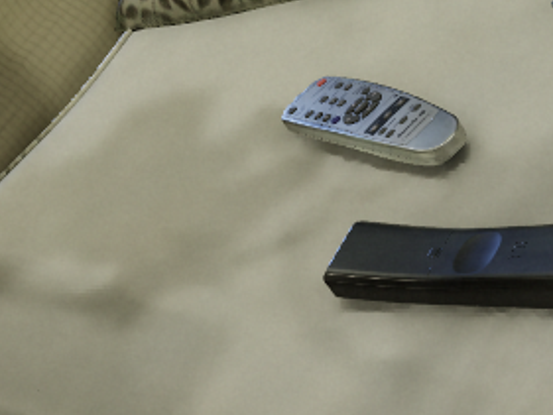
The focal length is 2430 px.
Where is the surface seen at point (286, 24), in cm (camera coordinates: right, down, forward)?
(0.7, -12.6, 168.8)

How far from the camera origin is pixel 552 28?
1516 millimetres

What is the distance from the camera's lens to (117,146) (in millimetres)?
1686

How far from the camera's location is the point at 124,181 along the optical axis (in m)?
1.640

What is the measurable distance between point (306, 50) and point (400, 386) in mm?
375

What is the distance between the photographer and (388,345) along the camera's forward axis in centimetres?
136.8

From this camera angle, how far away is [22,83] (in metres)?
1.789

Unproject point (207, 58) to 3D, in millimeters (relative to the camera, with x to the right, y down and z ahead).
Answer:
(-48, -105, 1716)

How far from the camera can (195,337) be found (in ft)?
4.821

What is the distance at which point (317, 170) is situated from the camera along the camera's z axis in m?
1.534

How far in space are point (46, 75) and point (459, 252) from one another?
531mm

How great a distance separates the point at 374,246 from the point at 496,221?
0.072 m

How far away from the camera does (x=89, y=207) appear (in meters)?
1.636
